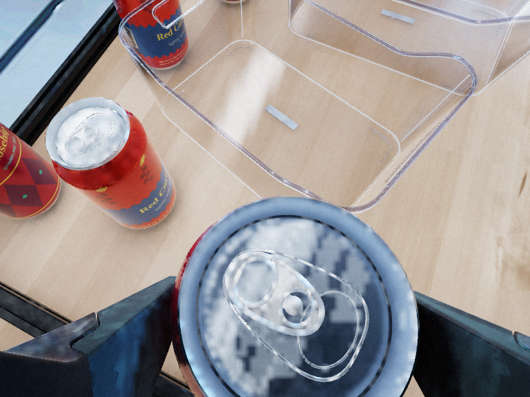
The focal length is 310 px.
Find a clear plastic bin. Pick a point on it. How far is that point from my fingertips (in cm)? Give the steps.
Where the fingertips would meet: at (280, 296), depth ≈ 10.4 cm
Clear plastic bin: at (309, 65), depth ≈ 33.9 cm
Forward = object depth − fingertip depth = 33.9 − 10.4 = 23.5 cm
Right of the fingertips ≈ 6.9 cm
Down from the fingertips ≈ -17.8 cm
Straight-line distance = √(forward² + right² + down²) = √(23.5² + 6.9² + (-17.8)²) = 30.3 cm
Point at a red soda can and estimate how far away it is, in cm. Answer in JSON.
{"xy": [138, 187], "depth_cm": 22.4}
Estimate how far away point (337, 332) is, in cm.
7.2
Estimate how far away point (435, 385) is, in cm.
7.6
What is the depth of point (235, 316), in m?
0.07
